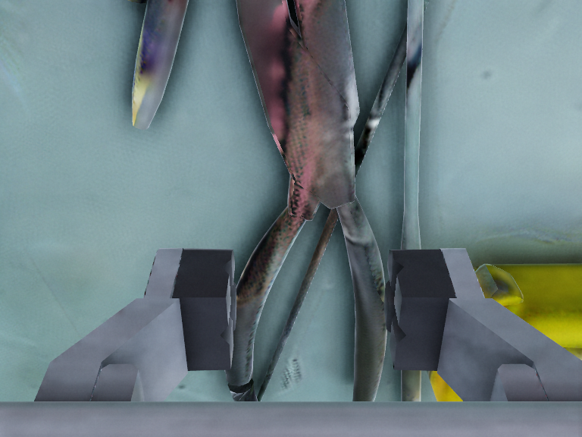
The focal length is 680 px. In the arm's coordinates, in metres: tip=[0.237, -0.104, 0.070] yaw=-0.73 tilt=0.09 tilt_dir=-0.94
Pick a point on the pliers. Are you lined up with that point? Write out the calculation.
Pliers: pixel (294, 59)
Going straight down, the gripper lands at: (291, 165)
Gap right in the picture ≈ 0.000 m
Gap up in the picture ≈ 0.028 m
Picture right, in the arm's axes = (cos(yaw), sin(yaw)) = (cos(-0.73), sin(-0.73)) = (0.745, -0.667)
Picture up, in the arm's axes = (-sin(yaw), cos(yaw)) = (0.667, 0.745)
Move = gap right × picture right + gap up × picture up = 0.000 × (0.745, -0.667) + 0.028 × (0.667, 0.745) = (0.019, 0.021) m
Target = tip + move = (0.237, -0.104) + (0.019, 0.021) = (0.256, -0.083) m
Length of the move = √(0.019² + 0.021²) = 0.028 m
Lined up (within 0.02 m)? 0.028 ≥ 0.02, so no
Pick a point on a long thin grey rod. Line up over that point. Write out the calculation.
Long thin grey rod: pixel (413, 235)
Going straight down, the gripper lands at: (291, 165)
Gap right in the picture ≈ 0.034 m
Gap up in the picture ≈ -0.026 m
Picture right, in the arm's axes = (cos(yaw), sin(yaw)) = (cos(-0.73), sin(-0.73)) = (0.745, -0.667)
Picture up, in the arm's axes = (-sin(yaw), cos(yaw)) = (0.667, 0.745)
Move = gap right × picture right + gap up × picture up = 0.034 × (0.745, -0.667) + (-0.026) × (0.667, 0.745) = (0.008, -0.042) m
Target = tip + move = (0.237, -0.104) + (0.008, -0.042) = (0.245, -0.146) m
Length of the move = √(0.008² + (-0.042)²) = 0.043 m
Lined up already (within 0.02 m)? 0.043 ≥ 0.02, so no
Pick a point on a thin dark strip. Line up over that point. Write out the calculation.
Thin dark strip: pixel (379, 105)
Going straight down, the gripper lands at: (291, 165)
Gap right in the picture ≈ 0.022 m
Gap up in the picture ≈ 0.013 m
Picture right, in the arm's axes = (cos(yaw), sin(yaw)) = (cos(-0.73), sin(-0.73)) = (0.745, -0.667)
Picture up, in the arm's axes = (-sin(yaw), cos(yaw)) = (0.667, 0.745)
Move = gap right × picture right + gap up × picture up = 0.022 × (0.745, -0.667) + 0.013 × (0.667, 0.745) = (0.025, -0.005) m
Target = tip + move = (0.237, -0.104) + (0.025, -0.005) = (0.262, -0.109) m
Length of the move = √(0.025² + (-0.005)²) = 0.025 m
Lined up already (within 0.02 m)? 0.025 ≥ 0.02, so no
